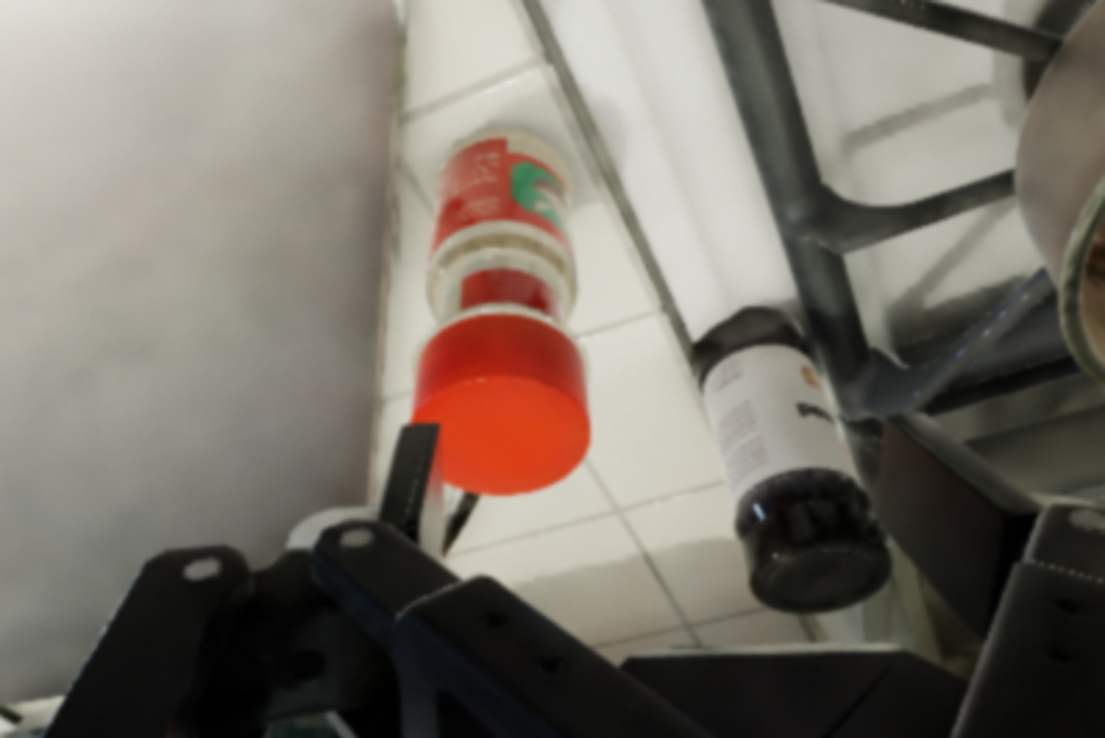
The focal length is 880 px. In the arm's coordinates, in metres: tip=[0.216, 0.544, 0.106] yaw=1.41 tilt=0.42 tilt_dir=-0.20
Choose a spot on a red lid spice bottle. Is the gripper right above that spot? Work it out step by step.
Red lid spice bottle: pixel (513, 213)
Where the gripper would land: (595, 98)
Gap right in the image ≈ -0.026 m
Gap up in the image ≈ -0.008 m
Image right, in the arm's axes = (cos(yaw), sin(yaw)) = (cos(1.41), sin(1.41)) = (0.160, 0.987)
Image up, in the arm's axes = (-sin(yaw), cos(yaw)) = (-0.987, 0.160)
Move = gap right × image right + gap up × image up = -0.026 × (0.160, 0.987) + (-0.008) × (-0.987, 0.160) = (0.004, -0.027) m
New position = tip + move = (0.216, 0.544) + (0.004, -0.027) = (0.220, 0.517) m
Length of the move = √(0.004² + (-0.027)²) = 0.027 m
Lined up (within 0.02 m)? 0.027 ≥ 0.02, so no
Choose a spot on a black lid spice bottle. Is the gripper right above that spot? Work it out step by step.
Black lid spice bottle: pixel (789, 424)
Where the gripper would land: (595, 98)
Gap right in the image ≈ 0.066 m
Gap up in the image ≈ -0.095 m
Image right, in the arm's axes = (cos(yaw), sin(yaw)) = (cos(1.41), sin(1.41)) = (0.160, 0.987)
Image up, in the arm's axes = (-sin(yaw), cos(yaw)) = (-0.987, 0.160)
Move = gap right × image right + gap up × image up = 0.066 × (0.160, 0.987) + (-0.095) × (-0.987, 0.160) = (0.104, 0.050) m
New position = tip + move = (0.216, 0.544) + (0.104, 0.050) = (0.320, 0.594) m
Length of the move = √(0.104² + 0.050²) = 0.115 m
Lined up (within 0.02 m)? 0.115 ≥ 0.02, so no
